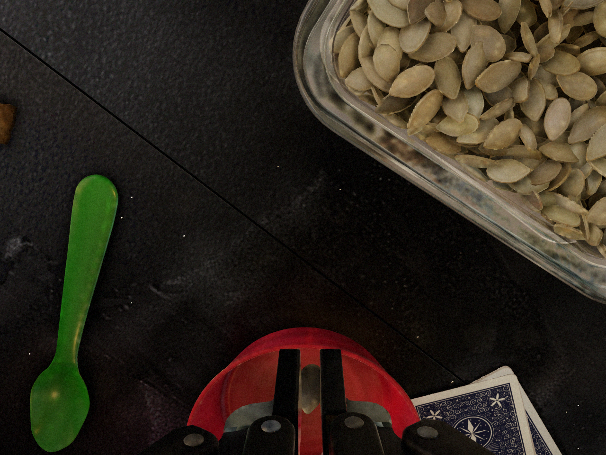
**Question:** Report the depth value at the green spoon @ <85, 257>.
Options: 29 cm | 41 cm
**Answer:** 29 cm

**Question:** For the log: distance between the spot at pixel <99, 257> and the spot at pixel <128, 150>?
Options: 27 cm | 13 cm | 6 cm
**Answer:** 6 cm

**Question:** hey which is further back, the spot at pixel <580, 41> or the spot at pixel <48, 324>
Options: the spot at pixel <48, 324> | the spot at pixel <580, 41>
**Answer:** the spot at pixel <48, 324>

